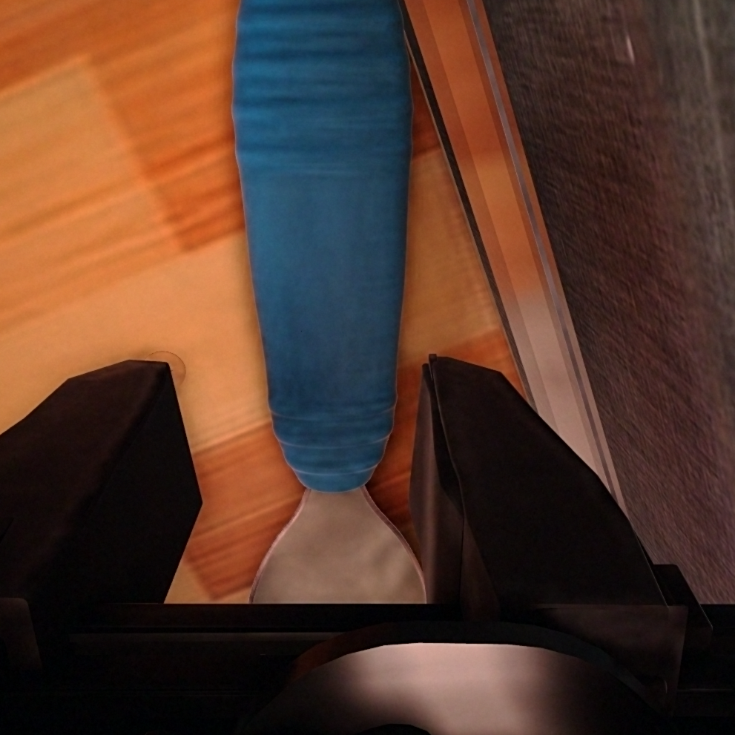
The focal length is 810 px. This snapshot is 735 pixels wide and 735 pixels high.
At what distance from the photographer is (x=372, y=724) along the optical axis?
0.053 meters

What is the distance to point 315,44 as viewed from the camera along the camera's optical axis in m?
0.099

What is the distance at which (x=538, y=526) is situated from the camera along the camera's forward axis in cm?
6.7

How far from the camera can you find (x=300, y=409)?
117 mm

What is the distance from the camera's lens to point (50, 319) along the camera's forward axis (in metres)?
0.122

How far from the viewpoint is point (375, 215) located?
10.6 centimetres

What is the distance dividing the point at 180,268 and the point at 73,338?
0.066 ft

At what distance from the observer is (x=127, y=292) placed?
0.122 m

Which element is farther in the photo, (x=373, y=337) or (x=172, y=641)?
(x=373, y=337)

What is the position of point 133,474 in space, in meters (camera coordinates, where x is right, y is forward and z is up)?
(-0.025, 0.087, -0.012)

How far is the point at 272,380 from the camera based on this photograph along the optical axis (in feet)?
0.385

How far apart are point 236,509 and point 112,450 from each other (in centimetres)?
5.9

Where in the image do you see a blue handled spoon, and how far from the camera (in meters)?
[330,198], 0.104 meters

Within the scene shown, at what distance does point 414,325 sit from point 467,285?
0.011 meters

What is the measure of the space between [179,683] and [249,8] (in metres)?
0.079

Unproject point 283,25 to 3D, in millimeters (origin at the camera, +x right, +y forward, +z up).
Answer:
(-10, 99, 42)

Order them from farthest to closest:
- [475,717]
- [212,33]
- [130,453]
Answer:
[212,33], [130,453], [475,717]

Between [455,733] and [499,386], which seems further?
[499,386]
